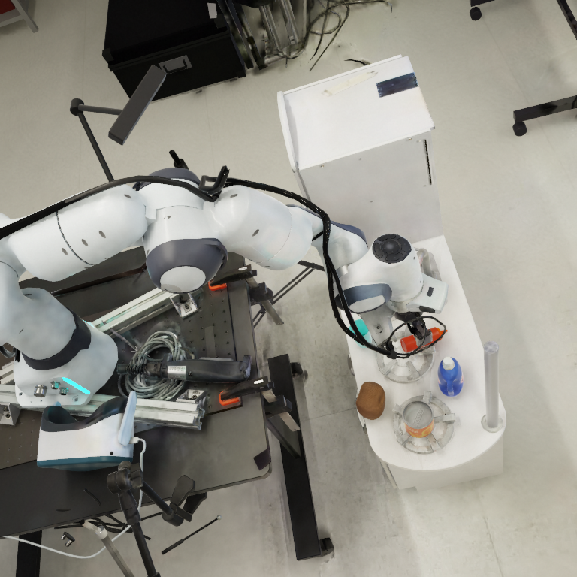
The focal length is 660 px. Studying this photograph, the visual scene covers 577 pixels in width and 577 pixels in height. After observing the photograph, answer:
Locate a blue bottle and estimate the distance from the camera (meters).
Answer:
[445,380], 1.415 meters

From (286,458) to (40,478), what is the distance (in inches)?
30.37

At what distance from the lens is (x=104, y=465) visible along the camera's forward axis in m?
1.17

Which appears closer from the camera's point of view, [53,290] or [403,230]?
[53,290]

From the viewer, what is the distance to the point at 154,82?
1297 mm

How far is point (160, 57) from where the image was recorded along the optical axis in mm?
2833

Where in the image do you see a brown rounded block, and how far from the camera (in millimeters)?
[373, 399], 1456 millimeters

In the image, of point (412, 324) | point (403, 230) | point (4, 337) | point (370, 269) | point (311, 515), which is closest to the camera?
point (4, 337)

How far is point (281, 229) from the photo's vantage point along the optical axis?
1061 mm

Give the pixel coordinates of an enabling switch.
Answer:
(203, 368)

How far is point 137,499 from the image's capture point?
3.999ft

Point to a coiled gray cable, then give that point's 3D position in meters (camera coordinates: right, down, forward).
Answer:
(180, 352), at (-0.217, 0.129, 1.335)

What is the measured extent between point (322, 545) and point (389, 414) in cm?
49.8

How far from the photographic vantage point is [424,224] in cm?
166.3

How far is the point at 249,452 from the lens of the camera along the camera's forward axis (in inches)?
47.62

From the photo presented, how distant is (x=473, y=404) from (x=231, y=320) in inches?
22.26

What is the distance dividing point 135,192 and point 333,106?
26.26 inches

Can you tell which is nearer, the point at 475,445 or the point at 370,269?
the point at 370,269

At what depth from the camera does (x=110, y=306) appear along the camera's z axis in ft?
4.83

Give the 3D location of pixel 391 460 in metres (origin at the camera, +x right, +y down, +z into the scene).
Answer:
(0.225, 0.374, 1.446)

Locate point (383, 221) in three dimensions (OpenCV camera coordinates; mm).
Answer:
(233, -165, 1628)
